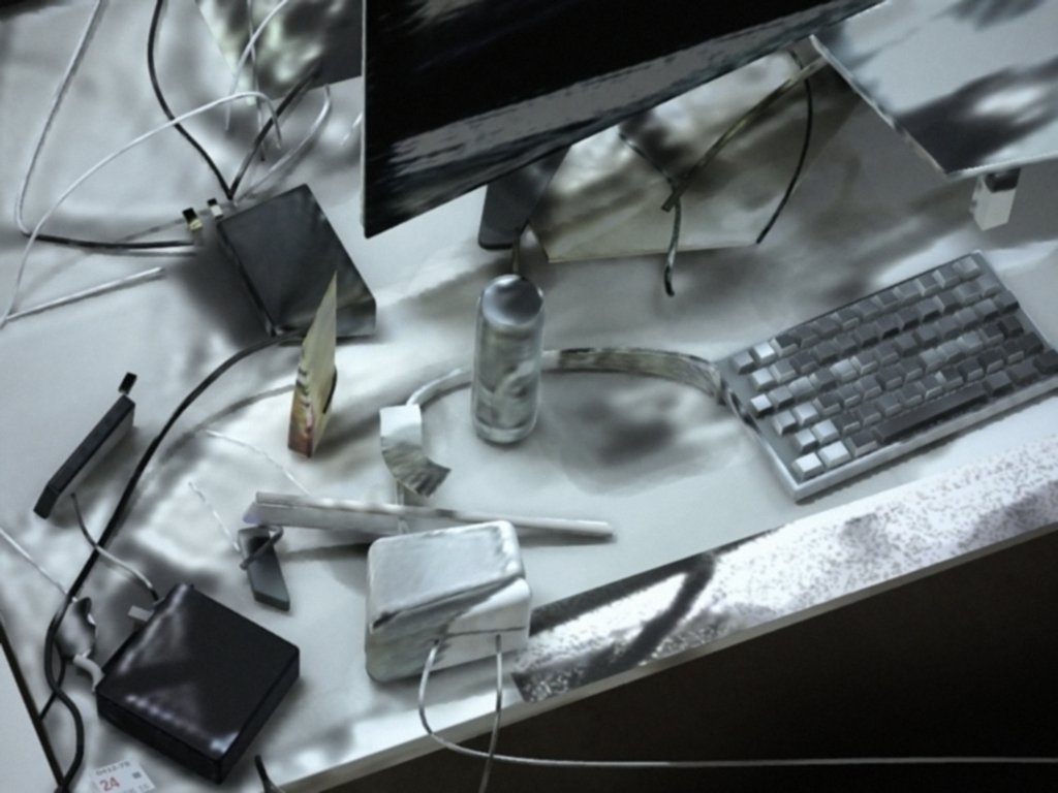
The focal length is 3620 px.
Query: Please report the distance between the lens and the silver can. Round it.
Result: Approx. 275 cm.
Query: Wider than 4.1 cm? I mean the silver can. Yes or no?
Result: Yes.
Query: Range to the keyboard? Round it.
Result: Approx. 279 cm.
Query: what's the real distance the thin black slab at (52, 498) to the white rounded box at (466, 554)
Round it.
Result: Approx. 32 cm.
